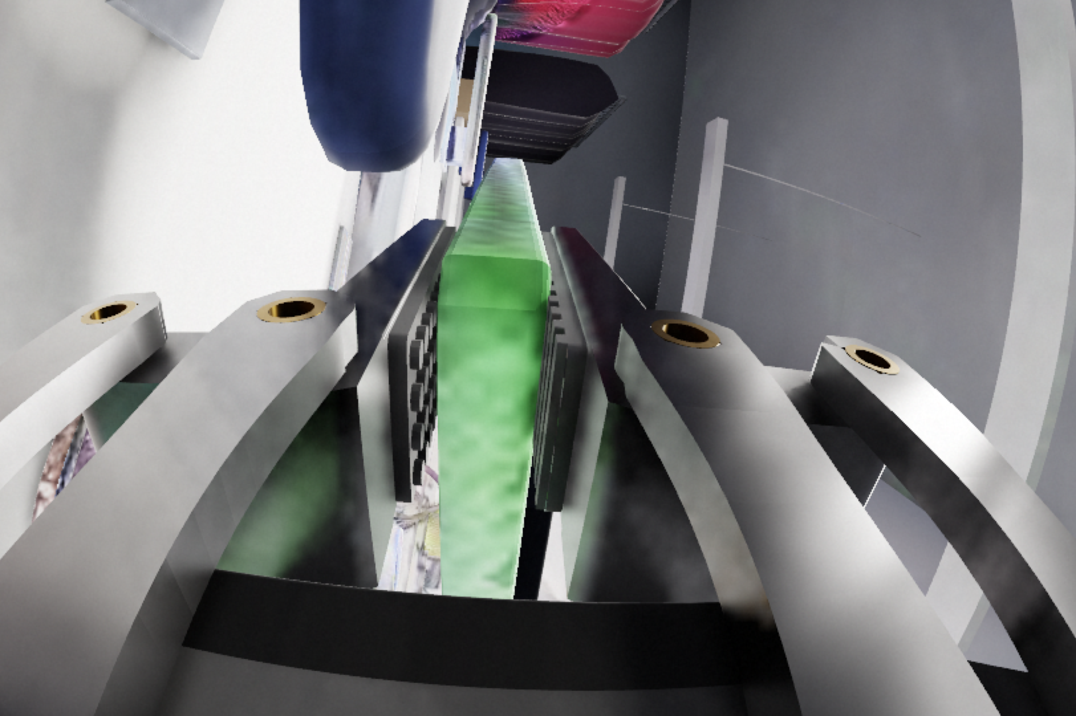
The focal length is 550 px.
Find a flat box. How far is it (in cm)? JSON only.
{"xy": [507, 234], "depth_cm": 8.0}
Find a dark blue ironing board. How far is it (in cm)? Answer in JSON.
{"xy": [382, 1], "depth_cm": 13.0}
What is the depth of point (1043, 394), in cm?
56.1
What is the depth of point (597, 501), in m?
0.048
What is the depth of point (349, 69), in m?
0.146
